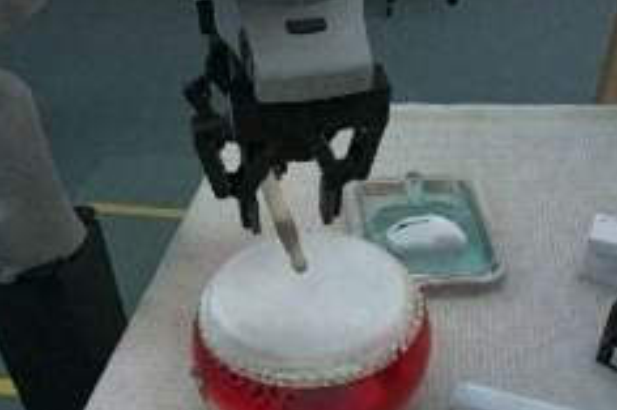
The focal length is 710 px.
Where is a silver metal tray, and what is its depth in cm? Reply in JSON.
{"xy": [448, 184], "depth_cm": 104.7}
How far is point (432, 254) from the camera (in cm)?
91.8
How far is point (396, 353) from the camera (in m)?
0.64
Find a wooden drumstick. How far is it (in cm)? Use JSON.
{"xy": [273, 205], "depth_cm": 59.9}
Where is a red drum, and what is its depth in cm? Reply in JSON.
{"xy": [291, 332], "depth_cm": 63.8}
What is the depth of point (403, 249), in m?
0.92
